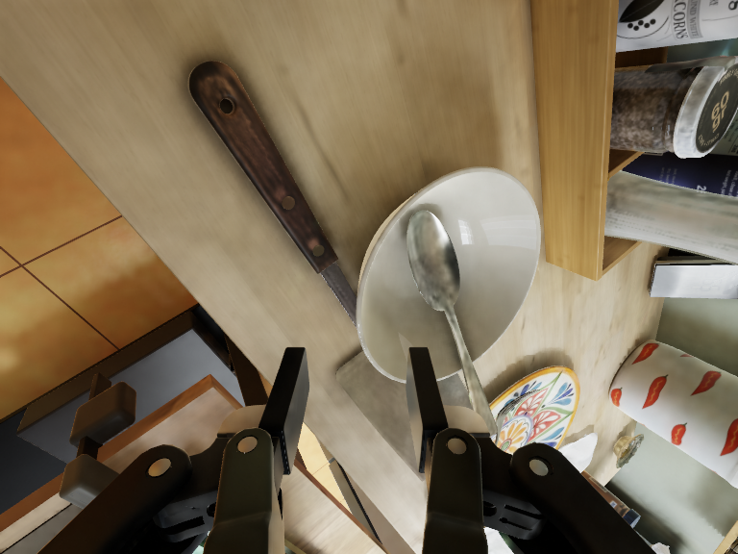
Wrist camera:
The spatula located at (x=212, y=81) is how far from the camera?
Answer:
14.6 cm
Is the spot at (x=221, y=339) more remote from the camera than the spoon located at (x=425, y=253)?
Answer:
Yep
Camera distance of the white cylinder located at (x=662, y=396)?
Answer:
51.7 cm
what's the real distance the white cylinder located at (x=662, y=396) to the spot at (x=447, y=338)
Answer:
47.7 cm
need distance the spoon located at (x=425, y=253) to the spatula located at (x=212, y=81)
Answer:
15.0 cm
Checking: how far is the spot at (x=447, y=338) from my camera right now?
Answer:
26.2 cm
Distance of the spot at (x=65, y=135) relative to the spot at (x=221, y=339)?
Answer:
101.8 cm
